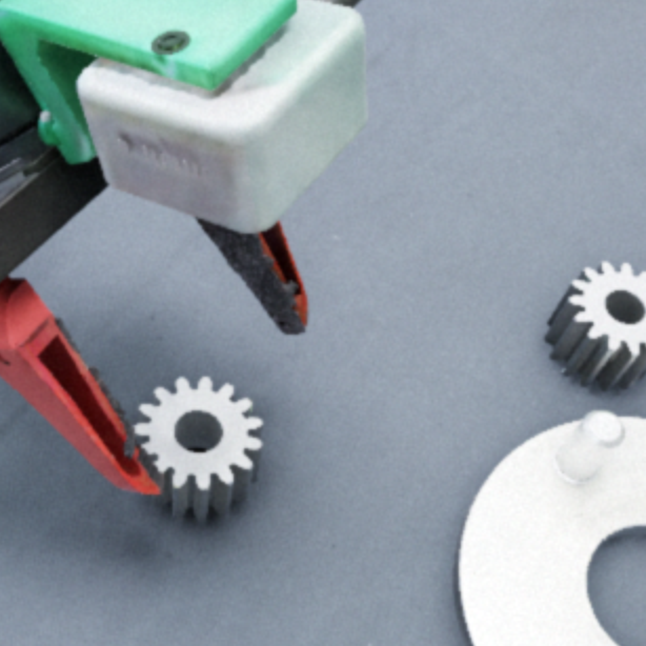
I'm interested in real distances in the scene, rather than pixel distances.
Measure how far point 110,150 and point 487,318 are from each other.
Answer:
They're about 8.5 inches apart.
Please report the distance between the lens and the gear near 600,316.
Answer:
About 13.6 inches.
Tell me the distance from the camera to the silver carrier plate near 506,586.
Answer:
Roughly 11.6 inches from the viewpoint.
